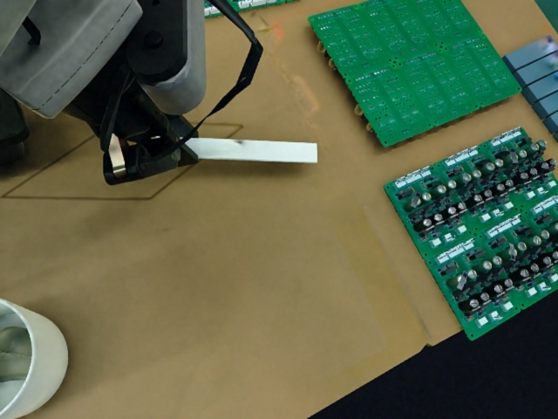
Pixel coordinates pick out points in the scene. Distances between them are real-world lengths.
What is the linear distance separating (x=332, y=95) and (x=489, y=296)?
0.878 feet

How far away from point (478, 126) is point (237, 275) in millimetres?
338

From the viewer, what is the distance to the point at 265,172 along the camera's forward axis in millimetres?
448

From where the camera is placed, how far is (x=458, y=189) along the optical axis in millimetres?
484

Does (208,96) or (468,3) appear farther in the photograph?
(468,3)

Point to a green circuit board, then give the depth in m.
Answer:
(407,87), 0.494 m

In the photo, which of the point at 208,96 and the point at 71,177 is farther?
the point at 208,96

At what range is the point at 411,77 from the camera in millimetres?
500

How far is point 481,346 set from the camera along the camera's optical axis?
1.231 metres

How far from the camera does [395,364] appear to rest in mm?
409

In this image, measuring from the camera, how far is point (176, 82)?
201 mm

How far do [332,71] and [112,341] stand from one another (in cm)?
36.2

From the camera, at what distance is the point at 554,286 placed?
46.7 centimetres

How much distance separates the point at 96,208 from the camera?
40.2 cm

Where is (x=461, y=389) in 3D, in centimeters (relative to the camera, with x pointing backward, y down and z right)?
(-117.9, 48.0, 48.7)

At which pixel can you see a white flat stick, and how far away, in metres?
(207, 144), 0.399 metres

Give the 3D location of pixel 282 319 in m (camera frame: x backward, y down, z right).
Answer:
(-0.402, 0.100, 0.003)

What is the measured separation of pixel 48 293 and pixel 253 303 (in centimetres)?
17.3

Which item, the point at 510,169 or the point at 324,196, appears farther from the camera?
the point at 510,169
